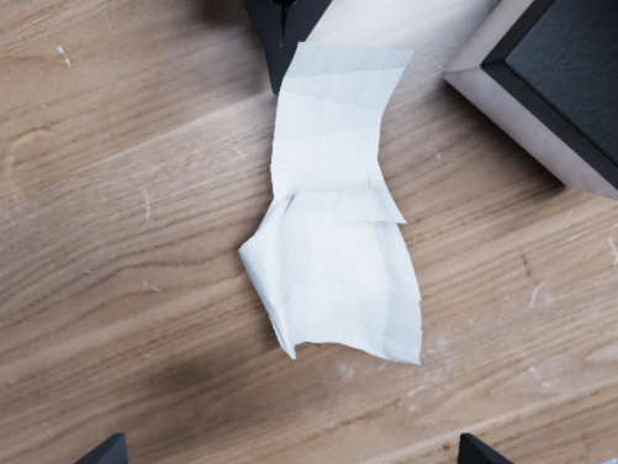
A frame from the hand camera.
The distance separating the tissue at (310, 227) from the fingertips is 6.5 inches.
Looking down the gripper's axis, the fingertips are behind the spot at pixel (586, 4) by 3.4 inches.
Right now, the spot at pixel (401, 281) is 6.2 inches from the gripper tips.
